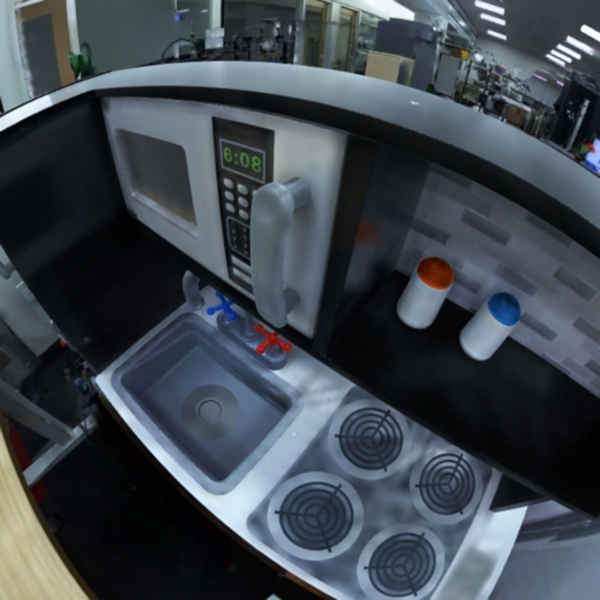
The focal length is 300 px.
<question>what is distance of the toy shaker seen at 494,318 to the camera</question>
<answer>188 mm</answer>
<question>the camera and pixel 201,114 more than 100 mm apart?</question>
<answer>yep</answer>
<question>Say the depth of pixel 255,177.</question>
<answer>155 mm</answer>
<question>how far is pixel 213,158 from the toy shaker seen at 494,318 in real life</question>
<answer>220 mm</answer>
